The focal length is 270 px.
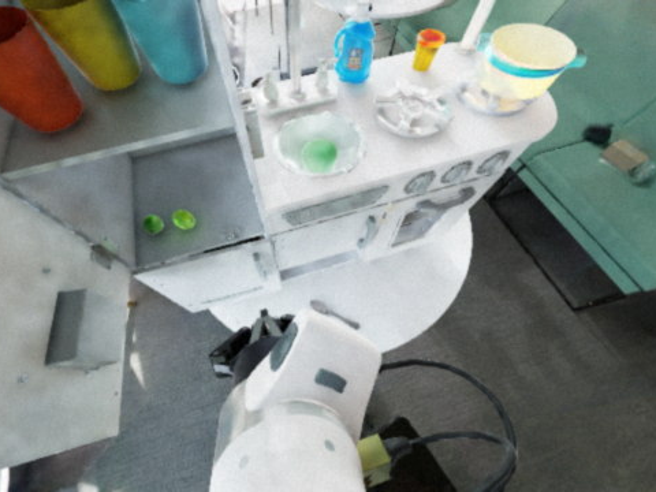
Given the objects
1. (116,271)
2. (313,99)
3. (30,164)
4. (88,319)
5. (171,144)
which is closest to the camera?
(30,164)

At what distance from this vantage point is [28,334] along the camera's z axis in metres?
0.233

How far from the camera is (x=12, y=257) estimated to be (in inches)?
9.07

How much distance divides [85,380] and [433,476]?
70.0cm

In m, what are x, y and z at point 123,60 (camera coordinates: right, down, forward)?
(-0.223, -0.201, 0.262)

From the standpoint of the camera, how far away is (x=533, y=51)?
546mm

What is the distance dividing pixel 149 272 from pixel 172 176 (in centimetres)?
21.1

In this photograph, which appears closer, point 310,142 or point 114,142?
point 114,142

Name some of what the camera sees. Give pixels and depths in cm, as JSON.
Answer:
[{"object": "toy pot", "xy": [514, 77], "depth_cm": 48.5}, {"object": "blue soap bottle", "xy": [354, 66], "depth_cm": 52.6}, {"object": "sink basin", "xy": [289, 141], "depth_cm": 51.5}]

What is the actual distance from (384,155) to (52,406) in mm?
553

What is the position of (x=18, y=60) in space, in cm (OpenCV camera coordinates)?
(-26.0, -15.6, 19.0)

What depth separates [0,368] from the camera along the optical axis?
203 mm

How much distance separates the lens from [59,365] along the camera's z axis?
0.260m

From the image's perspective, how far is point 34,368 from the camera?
0.234m

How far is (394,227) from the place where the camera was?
2.161 feet

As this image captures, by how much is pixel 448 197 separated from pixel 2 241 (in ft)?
2.300

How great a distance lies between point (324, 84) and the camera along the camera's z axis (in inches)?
20.01

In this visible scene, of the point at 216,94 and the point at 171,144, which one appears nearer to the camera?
the point at 216,94
